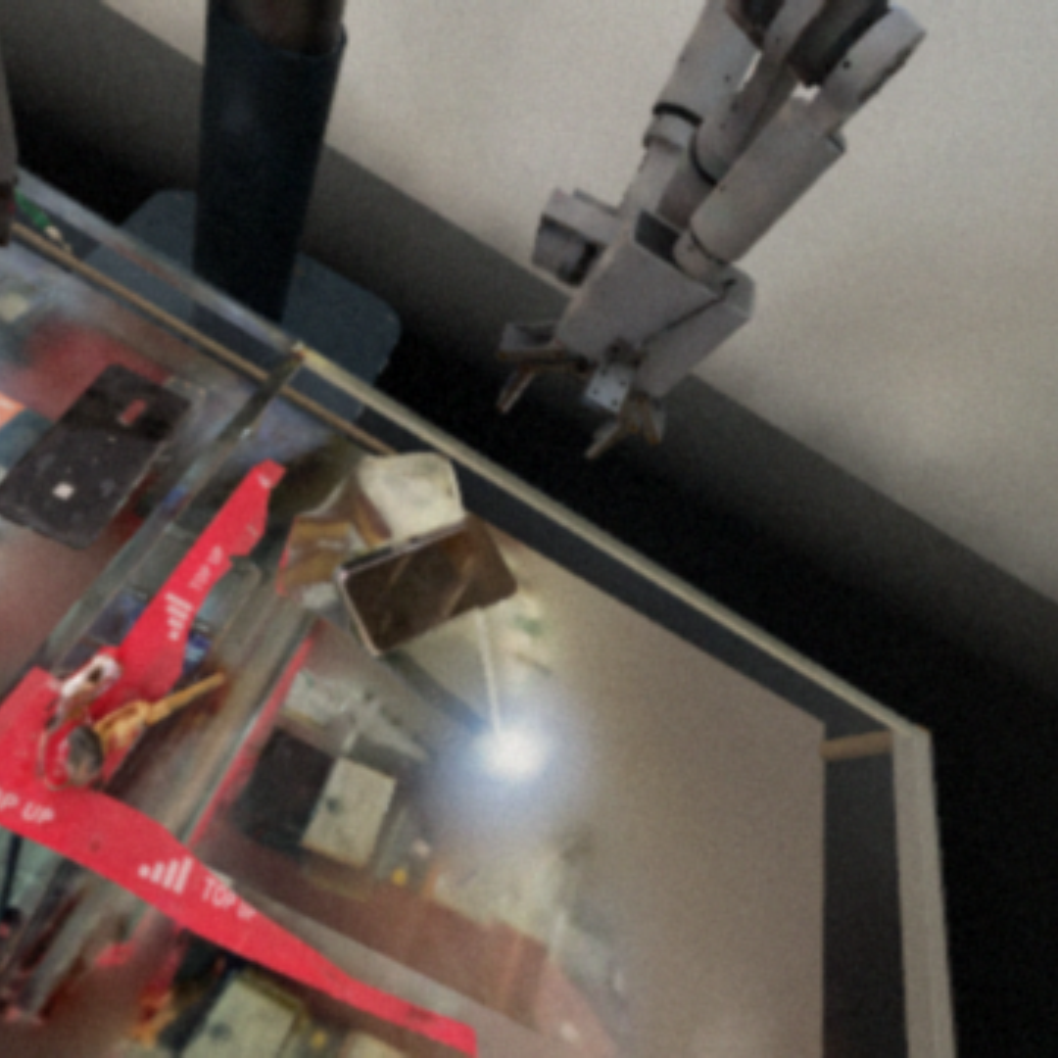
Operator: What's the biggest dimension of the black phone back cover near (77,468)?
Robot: About 6.3 inches.
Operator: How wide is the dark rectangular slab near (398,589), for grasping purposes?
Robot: About 3.4 inches.
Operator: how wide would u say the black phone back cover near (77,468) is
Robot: About 3.1 inches.
